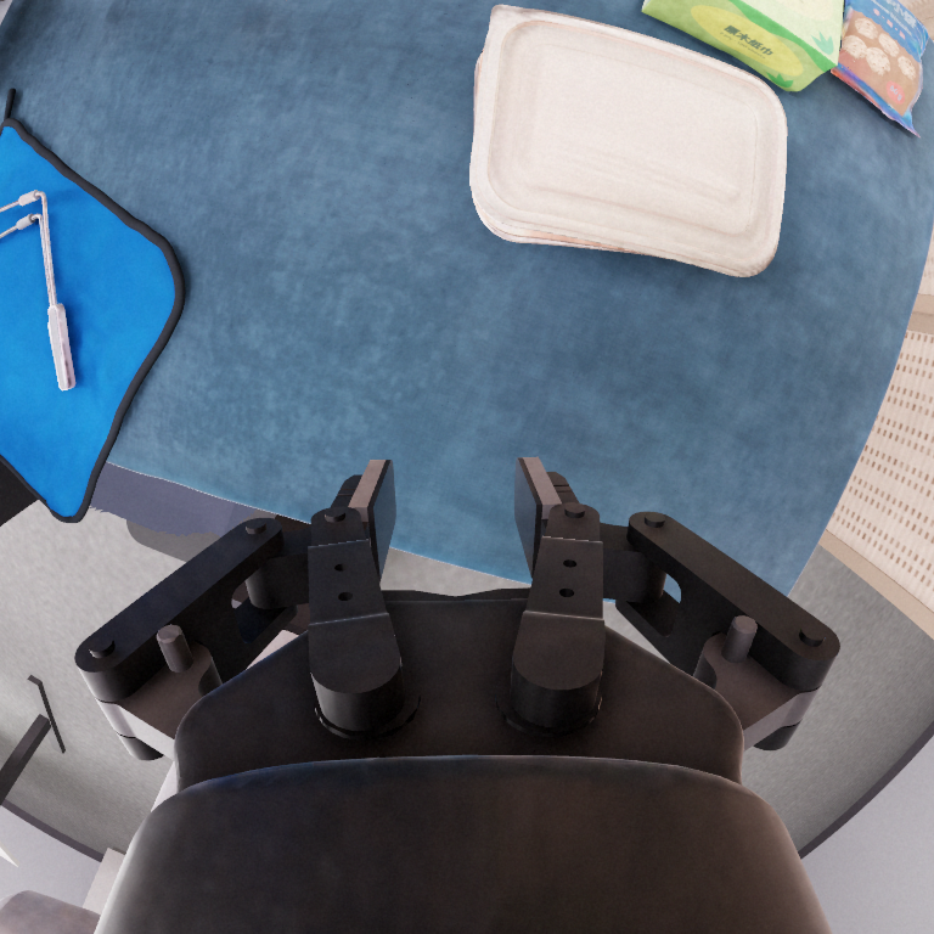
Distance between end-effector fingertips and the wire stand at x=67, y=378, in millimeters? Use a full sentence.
From the fingertips, the distance to the wire stand at x=67, y=378 comes to 356 mm.
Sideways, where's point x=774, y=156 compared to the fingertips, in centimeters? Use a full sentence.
The side offset from the fingertips to point x=774, y=156 works out to 18.9 cm to the right.
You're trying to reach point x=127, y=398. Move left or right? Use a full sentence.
To grasp point x=127, y=398, the jaws have to slide left.
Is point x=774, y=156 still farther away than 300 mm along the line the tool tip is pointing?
No
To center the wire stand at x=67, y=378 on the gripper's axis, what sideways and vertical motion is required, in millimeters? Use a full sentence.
Aligning the claw with the wire stand at x=67, y=378 in gripper coordinates takes 310 mm to the left and 17 mm up.
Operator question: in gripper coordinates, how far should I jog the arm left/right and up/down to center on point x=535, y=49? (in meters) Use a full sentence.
In the end effector's frame, pointing the fingers straight at point x=535, y=49 calls for a shift of 0.043 m to the right and 0.198 m up.
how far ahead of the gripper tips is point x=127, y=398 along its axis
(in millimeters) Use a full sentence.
Ignoring sideways offset, point x=127, y=398 is ahead of the fingertips along the gripper's pointing direction by 187 mm.
